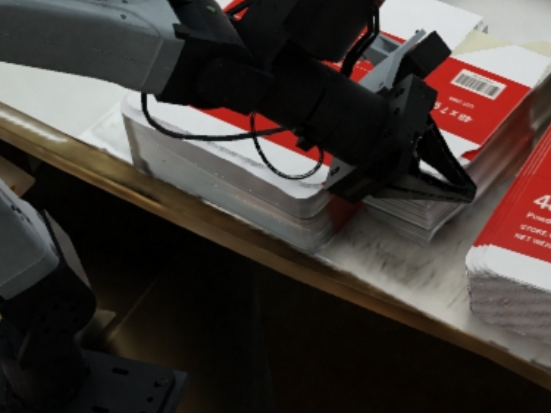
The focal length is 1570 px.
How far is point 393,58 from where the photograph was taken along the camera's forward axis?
119.0 cm

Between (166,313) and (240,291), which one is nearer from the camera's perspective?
(166,313)

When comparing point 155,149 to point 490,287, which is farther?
point 155,149

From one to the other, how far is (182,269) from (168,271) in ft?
0.107

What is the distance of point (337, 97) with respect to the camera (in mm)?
1148

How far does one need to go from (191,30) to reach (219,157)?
11.79 inches

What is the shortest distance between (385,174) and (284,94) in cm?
10.1

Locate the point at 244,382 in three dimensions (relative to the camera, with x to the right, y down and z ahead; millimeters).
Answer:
(-42, 238, 2116)

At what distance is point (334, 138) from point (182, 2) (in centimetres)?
15.2

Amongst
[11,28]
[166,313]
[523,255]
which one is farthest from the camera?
[166,313]

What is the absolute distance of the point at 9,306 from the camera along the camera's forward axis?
1.160 metres

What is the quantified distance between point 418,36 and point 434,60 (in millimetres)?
23

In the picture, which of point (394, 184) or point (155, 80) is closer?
point (155, 80)

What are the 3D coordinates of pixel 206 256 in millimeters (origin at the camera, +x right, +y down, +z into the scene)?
(-84, 61, 1911)

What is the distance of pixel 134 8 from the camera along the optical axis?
3.478 feet

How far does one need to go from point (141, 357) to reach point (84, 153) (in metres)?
0.410

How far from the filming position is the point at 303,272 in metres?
1.369

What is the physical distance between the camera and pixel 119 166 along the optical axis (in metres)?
1.482

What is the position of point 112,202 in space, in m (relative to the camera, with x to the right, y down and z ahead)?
(-0.199, -0.005, 1.923)

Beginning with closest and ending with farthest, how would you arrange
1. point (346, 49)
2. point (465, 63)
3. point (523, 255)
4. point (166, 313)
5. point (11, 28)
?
point (11, 28) → point (346, 49) → point (523, 255) → point (465, 63) → point (166, 313)

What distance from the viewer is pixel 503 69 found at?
1396mm

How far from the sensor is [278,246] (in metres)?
1.386

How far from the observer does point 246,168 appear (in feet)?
4.415
